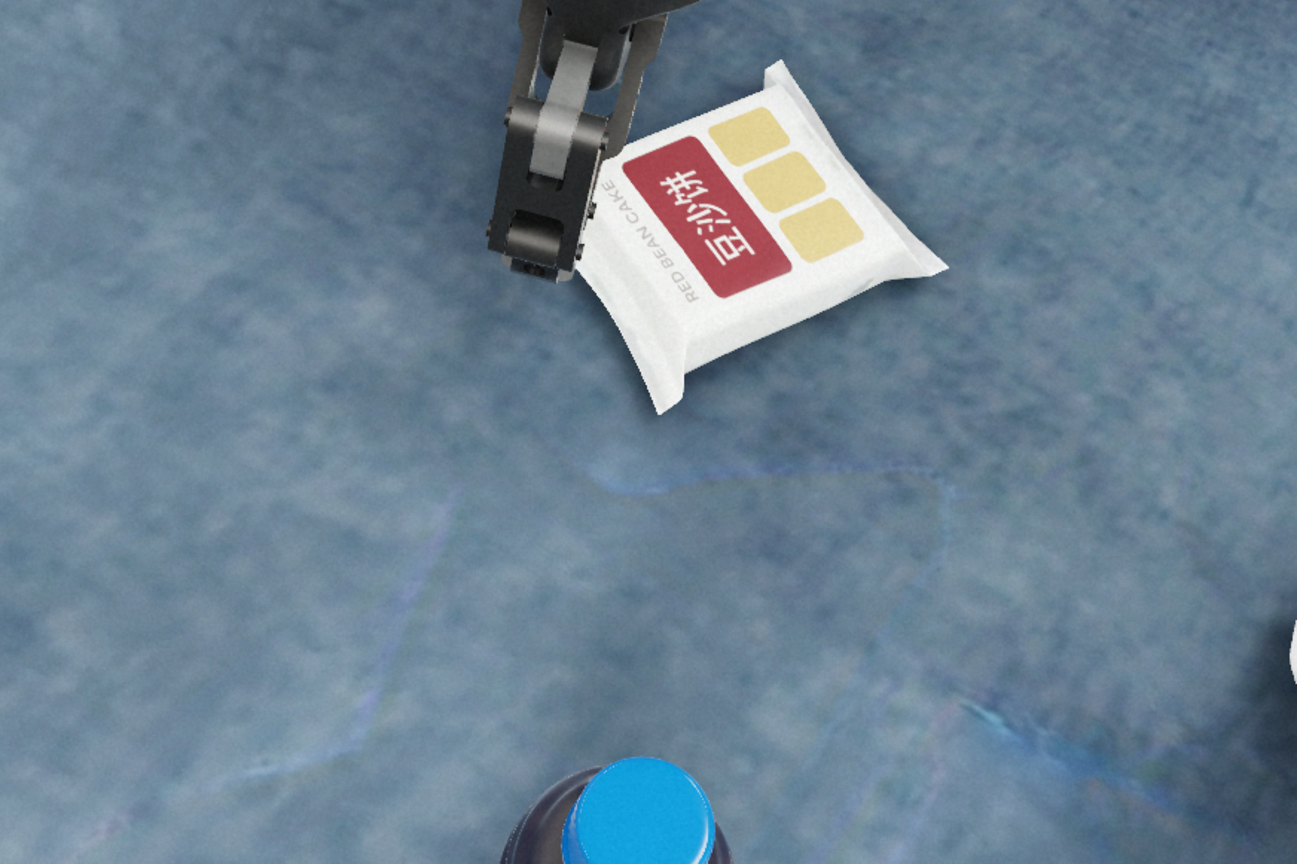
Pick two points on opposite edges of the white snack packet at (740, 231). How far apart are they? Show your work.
True span ≈ 9.4 cm
Endpoints: (605, 307), (853, 169)
Apparent span = √((853 - 605)² + (307 - 169)²) = 284 px
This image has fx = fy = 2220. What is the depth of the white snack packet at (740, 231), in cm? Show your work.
Distance from the camera = focal length × true span / apparent span = 2220 × 9.4 / 284 = 73.5 cm
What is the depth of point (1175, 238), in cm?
75.9
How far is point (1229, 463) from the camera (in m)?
0.718
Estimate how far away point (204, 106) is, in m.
0.750
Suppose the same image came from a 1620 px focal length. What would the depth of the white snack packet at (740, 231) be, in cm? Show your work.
Distance from the camera = focal length × true span / apparent span = 1620 × 9.4 / 284 = 53.6 cm
